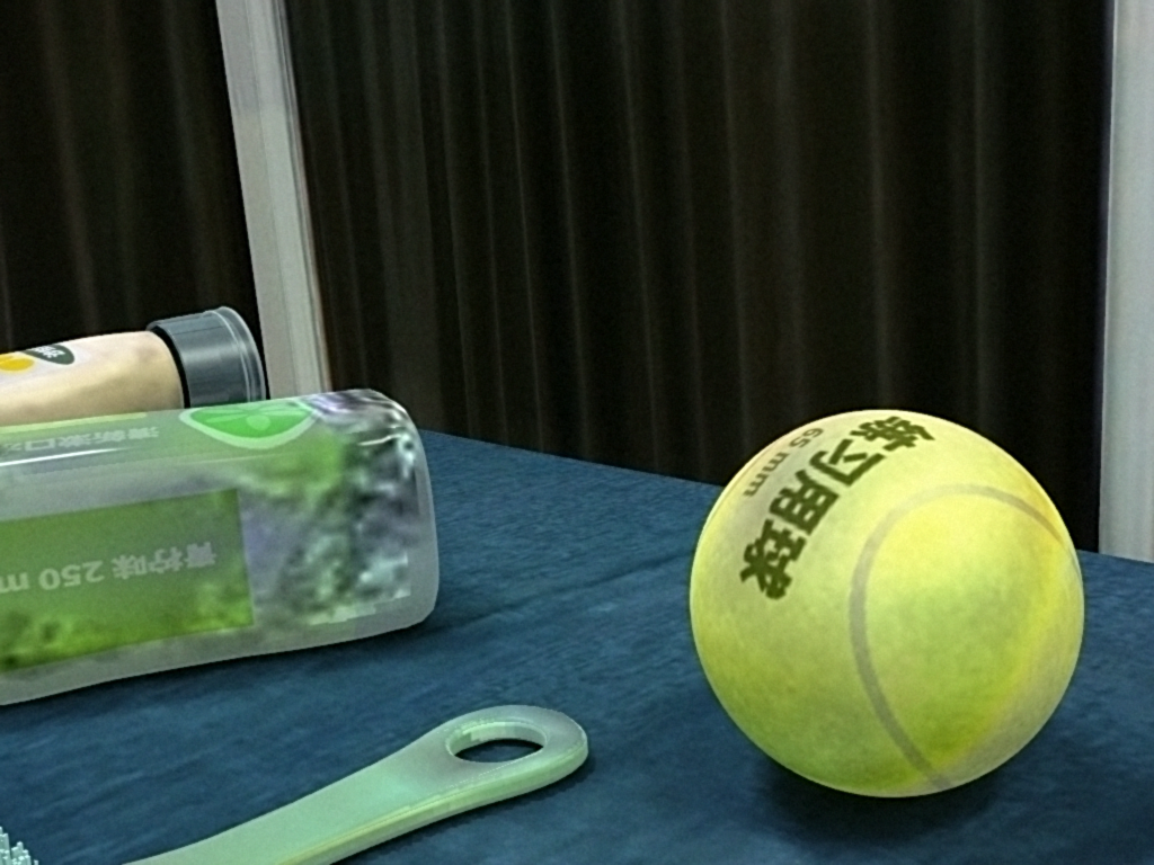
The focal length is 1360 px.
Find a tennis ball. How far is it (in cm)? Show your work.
Pixel: (878, 640)
Edge pixels: (689, 603), (1083, 603)
Apparent size = 1083 - 689 = 394 px
True size ≈ 6.2 cm
Depth = focal length × true size / apparent size = 1360 × 6.2 / 394 = 21.4 cm
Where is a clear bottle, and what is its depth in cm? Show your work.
Pixel: (145, 578)
Edge pixels: (196, 407), (222, 659)
Apparent size = √((222 - 196)² + (659 - 407)²) = 253 px
True size ≈ 5.9 cm
Depth = focal length × true size / apparent size = 1360 × 5.9 / 253 = 31.7 cm
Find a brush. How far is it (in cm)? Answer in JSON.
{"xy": [424, 787], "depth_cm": 23.4}
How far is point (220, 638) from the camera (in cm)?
30.6
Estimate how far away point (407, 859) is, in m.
0.222
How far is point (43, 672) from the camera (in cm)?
29.3
